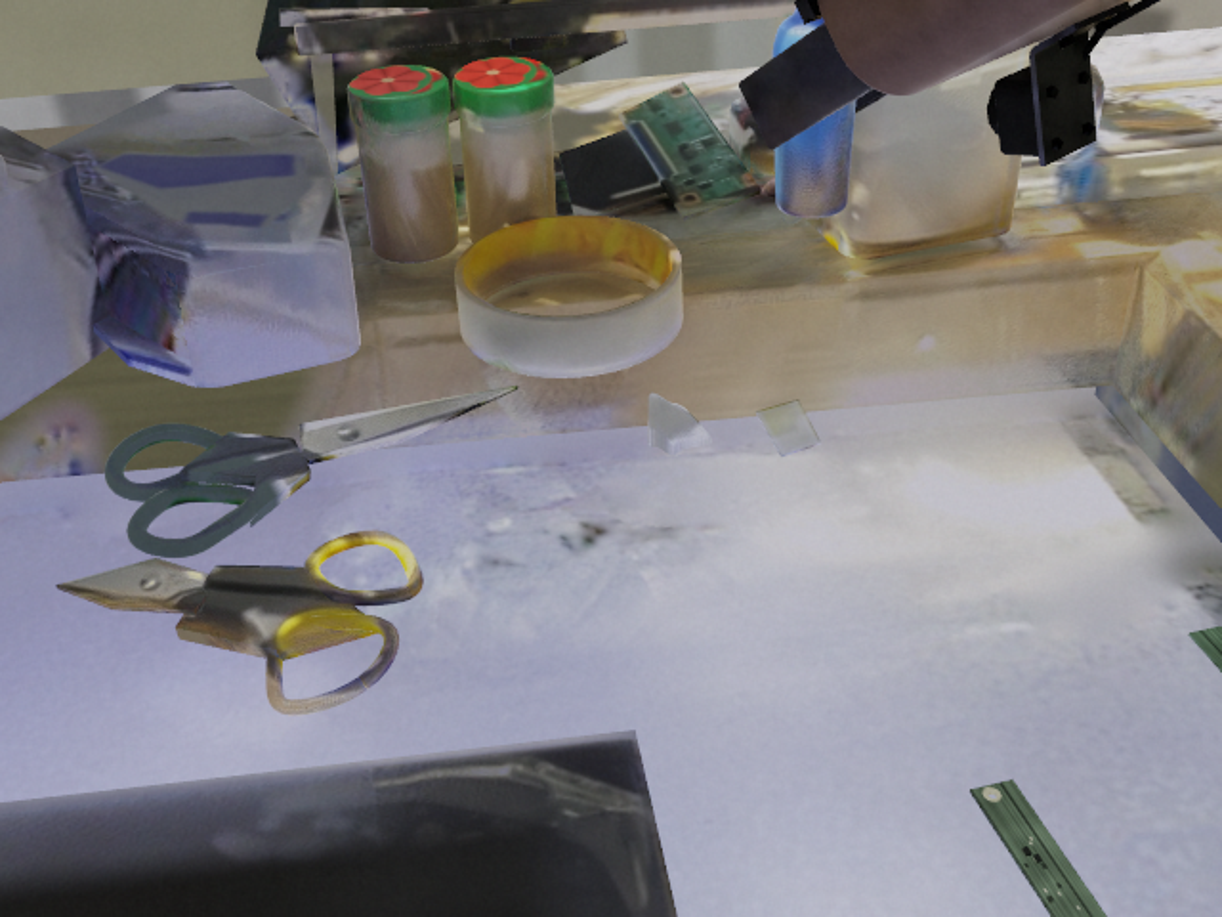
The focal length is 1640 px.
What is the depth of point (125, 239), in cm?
58.0
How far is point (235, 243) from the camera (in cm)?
58.0
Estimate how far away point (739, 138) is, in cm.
71.5
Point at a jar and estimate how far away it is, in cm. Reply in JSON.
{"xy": [382, 119], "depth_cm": 61.7}
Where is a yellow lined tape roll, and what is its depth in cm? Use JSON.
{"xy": [623, 346], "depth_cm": 58.9}
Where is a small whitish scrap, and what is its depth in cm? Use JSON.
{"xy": [665, 426], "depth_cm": 55.0}
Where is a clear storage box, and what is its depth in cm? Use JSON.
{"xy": [275, 277], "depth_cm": 57.4}
